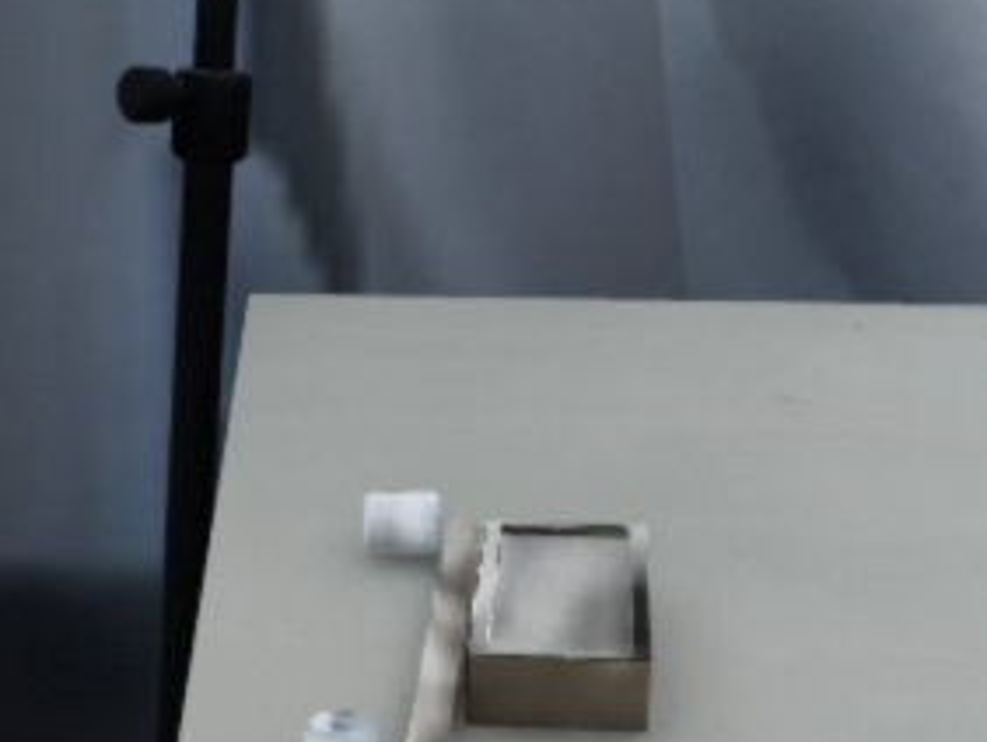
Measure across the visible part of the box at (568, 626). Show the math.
True size ~ 4.6 cm
Edge pixels: (469, 626), (650, 626)
Apparent size = 650 - 469 = 181 px
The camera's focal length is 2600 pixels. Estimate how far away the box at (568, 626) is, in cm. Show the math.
Depth = focal length * true size / apparent size = 2600 * 4.6 / 181 = 66.1 cm
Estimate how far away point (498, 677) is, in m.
0.647
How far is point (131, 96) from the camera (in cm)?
111.7
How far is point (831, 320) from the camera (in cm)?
107.7
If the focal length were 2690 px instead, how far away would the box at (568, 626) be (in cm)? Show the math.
Depth = focal length * true size / apparent size = 2690 * 4.6 / 181 = 68.4 cm
